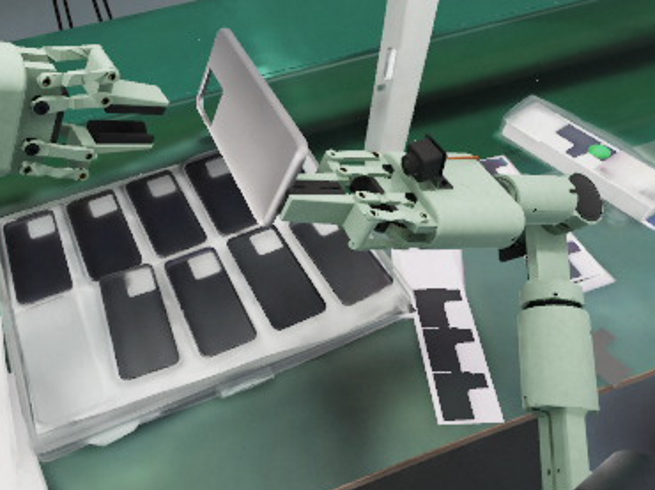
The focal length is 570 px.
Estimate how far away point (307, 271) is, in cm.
81.7
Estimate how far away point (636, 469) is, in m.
0.132
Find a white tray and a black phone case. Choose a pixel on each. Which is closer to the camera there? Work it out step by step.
White tray: pixel (68, 414), depth ~ 70.9 cm
Black phone case: pixel (98, 234), depth ~ 88.6 cm
Compare the depths: 70.9 < 88.6
Closer to the camera: white tray
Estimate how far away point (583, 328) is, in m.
0.528
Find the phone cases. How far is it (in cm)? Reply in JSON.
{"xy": [250, 131], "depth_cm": 44.2}
